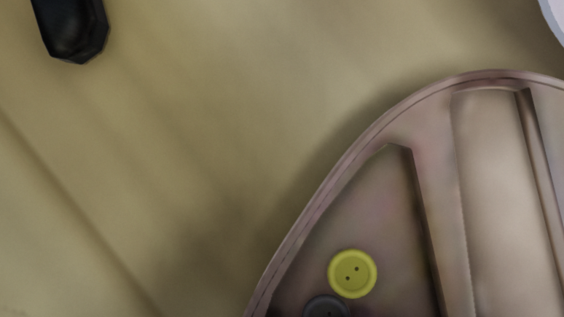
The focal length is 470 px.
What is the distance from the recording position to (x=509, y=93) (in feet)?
0.34

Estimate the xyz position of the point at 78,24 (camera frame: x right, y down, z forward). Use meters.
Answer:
(-0.056, -0.037, 0.134)

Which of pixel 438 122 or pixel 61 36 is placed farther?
pixel 61 36

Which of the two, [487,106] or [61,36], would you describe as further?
[61,36]

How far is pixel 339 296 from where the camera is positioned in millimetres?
109

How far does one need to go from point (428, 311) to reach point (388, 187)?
0.03 meters

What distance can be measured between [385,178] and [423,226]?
1.4 cm

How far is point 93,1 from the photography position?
13.5 cm

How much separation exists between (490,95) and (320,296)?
0.06 metres

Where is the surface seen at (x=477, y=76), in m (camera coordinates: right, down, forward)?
(0.042, -0.017, 0.097)

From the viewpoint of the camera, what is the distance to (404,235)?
0.353 feet

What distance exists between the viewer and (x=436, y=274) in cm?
10.1

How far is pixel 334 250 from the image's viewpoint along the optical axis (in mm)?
109

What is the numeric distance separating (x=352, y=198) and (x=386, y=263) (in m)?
0.02

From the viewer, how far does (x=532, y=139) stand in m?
0.10

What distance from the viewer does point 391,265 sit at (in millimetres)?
108
